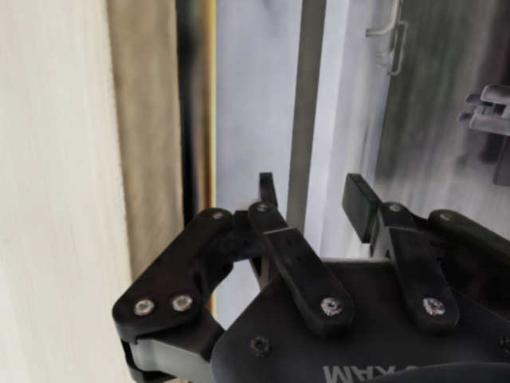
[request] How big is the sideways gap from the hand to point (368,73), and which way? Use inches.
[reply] right by 4.0 inches
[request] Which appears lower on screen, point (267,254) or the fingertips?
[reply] point (267,254)
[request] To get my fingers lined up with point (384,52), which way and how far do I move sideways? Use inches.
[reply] right by 6.1 inches
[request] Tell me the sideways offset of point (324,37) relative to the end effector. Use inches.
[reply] right by 1.2 inches
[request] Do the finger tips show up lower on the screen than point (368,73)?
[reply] yes
